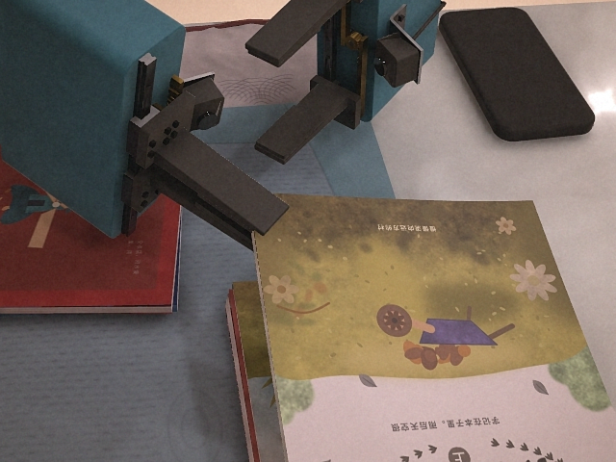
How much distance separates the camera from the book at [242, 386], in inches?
Estimated at 18.1 inches.
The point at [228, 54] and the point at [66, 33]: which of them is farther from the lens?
It's the point at [228, 54].
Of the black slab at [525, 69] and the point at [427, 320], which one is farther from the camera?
The black slab at [525, 69] is farther.
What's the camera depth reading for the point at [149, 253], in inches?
About 20.6 inches.
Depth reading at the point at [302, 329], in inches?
Roughly 16.1 inches from the viewpoint.
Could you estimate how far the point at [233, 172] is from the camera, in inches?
Its depth is about 17.4 inches.
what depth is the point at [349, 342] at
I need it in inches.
Estimated at 16.2 inches.
